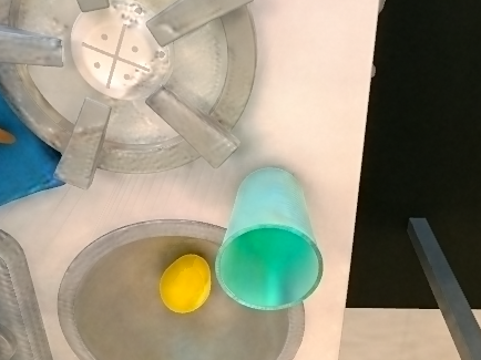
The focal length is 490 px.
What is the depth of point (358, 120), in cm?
26.2
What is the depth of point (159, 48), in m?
0.233
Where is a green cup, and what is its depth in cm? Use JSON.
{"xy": [280, 265], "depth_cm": 25.3}
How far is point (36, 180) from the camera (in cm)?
26.8
